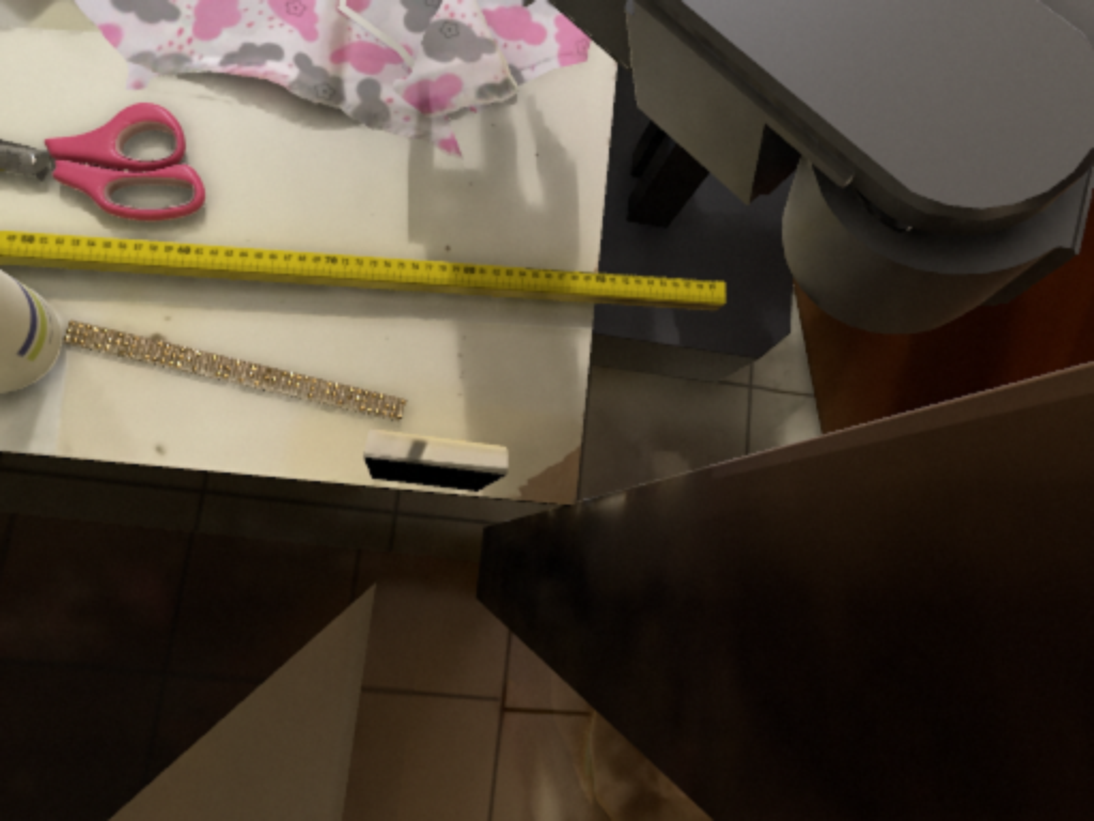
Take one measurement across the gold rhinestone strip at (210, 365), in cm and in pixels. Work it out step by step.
Physical size ≈ 23.6 cm
Opposite edges: (66, 331), (403, 411)
Size in pixels = √((403 - 66)² + (411 - 331)²) = 346 px
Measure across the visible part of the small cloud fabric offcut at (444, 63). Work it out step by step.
Physical size ≈ 9.4 cm
Opposite edges: (393, 89), (494, 40)
Size in pixels = √((494 - 393)² + (89 - 40)²) = 112 px
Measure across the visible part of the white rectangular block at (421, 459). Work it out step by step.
Physical size ≈ 6.8 cm
Opposite edges: (363, 452), (508, 471)
Size in pixels = √((508 - 363)² + (471 - 452)²) = 146 px
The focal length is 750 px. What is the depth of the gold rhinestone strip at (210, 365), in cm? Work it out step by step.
Distance = focal length · physical size / size in pixels = 750 · 23.6 / 346 = 51.2 cm
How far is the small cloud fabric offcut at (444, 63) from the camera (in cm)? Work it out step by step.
Distance = focal length · physical size / size in pixels = 750 · 9.4 / 112 = 62.9 cm
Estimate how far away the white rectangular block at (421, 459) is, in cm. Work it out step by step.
Distance = focal length · physical size / size in pixels = 750 · 6.8 / 146 = 34.9 cm
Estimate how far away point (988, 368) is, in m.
1.183
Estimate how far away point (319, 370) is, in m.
0.550
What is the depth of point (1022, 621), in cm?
15.6
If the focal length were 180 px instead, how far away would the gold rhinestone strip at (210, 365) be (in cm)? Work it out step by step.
Distance = focal length · physical size / size in pixels = 180 · 23.6 / 346 = 12.3 cm
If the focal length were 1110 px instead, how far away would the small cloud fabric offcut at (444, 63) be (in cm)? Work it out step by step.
Distance = focal length · physical size / size in pixels = 1110 · 9.4 / 112 = 93.2 cm
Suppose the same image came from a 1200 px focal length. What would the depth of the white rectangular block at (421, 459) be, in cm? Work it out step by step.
Distance = focal length · physical size / size in pixels = 1200 · 6.8 / 146 = 55.9 cm
